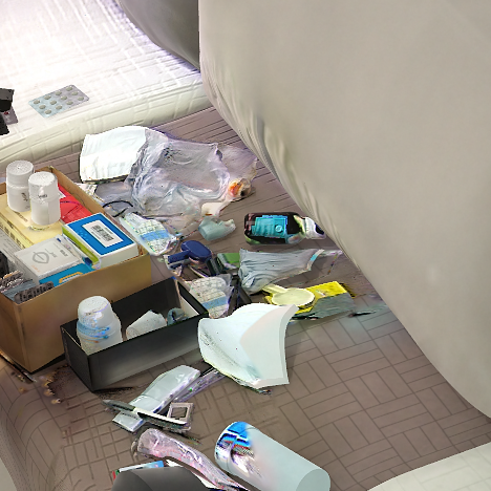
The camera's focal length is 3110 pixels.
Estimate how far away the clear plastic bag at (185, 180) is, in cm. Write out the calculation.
Real span ~ 13.4 cm
Edges: (131, 169), (227, 189)
Span in pixels = sqrt((227 - 131)**2 + (189 - 169)**2) = 98 px
Depth = focal length * real span / span in pixels = 3110 * 13.4 / 98 = 425.2 cm
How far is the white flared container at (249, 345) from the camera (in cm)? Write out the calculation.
Real span ~ 10.9 cm
Edges: (199, 344), (284, 347)
Span in pixels = sqrt((284 - 199)**2 + (347 - 344)**2) = 85 px
Depth = focal length * real span / span in pixels = 3110 * 10.9 / 85 = 398.8 cm
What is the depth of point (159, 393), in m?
3.882
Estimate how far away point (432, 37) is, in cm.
373.0
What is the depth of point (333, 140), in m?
3.899
